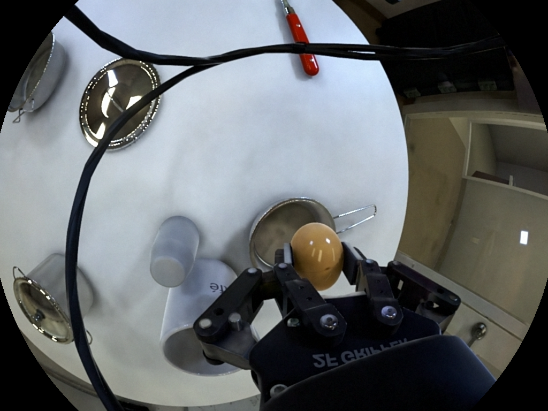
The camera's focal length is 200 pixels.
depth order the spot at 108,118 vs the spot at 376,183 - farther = spot at 376,183
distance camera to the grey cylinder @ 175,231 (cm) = 15
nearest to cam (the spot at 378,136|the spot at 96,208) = spot at 96,208
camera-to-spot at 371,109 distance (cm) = 22
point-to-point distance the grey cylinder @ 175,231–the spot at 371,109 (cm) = 27
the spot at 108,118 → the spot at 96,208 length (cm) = 9
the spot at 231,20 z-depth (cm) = 14
